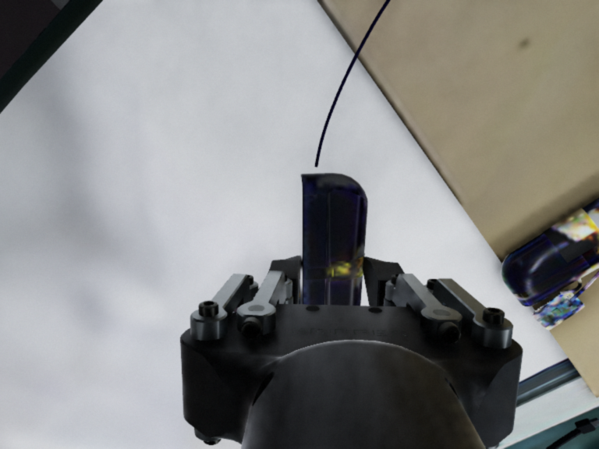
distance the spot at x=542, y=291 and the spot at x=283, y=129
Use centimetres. 19.7 cm
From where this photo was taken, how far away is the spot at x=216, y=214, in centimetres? 29.1 cm
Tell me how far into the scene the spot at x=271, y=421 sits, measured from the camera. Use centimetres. 7.7 cm
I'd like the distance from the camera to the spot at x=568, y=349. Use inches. 12.7 in
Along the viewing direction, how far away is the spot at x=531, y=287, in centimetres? 28.5 cm
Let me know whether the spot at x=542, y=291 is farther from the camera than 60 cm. No
